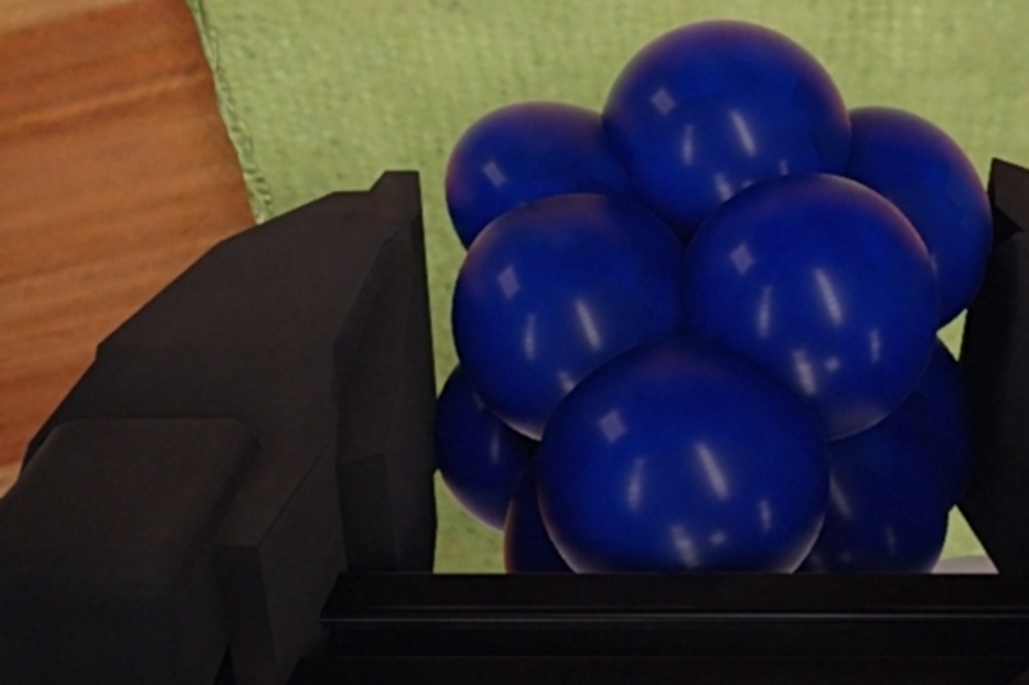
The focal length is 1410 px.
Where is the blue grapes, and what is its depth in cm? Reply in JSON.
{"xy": [823, 415], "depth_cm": 8.8}
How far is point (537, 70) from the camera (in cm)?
16.1
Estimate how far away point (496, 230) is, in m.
0.09
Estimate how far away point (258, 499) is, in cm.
7.1
